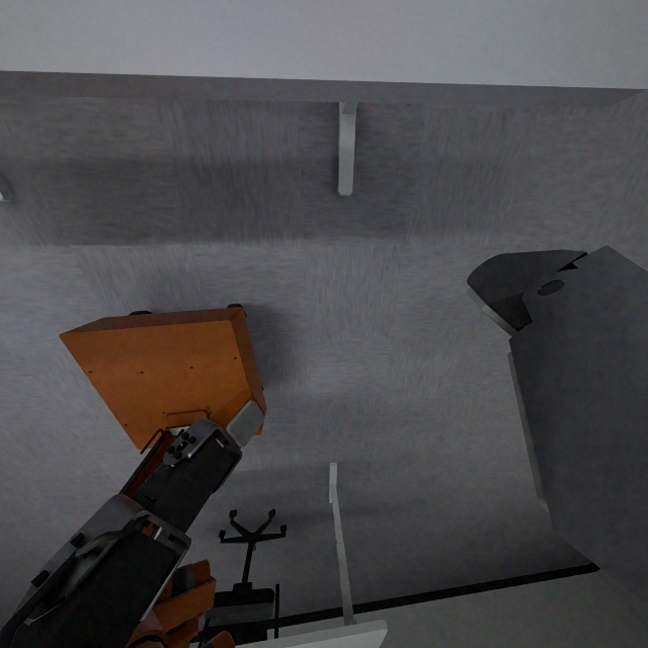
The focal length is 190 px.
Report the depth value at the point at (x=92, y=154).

about 70.3 centimetres

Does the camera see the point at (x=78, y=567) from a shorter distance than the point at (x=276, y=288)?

yes

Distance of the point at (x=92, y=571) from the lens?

about 7.2 centimetres

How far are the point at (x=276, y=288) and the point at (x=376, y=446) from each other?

about 147.6 centimetres

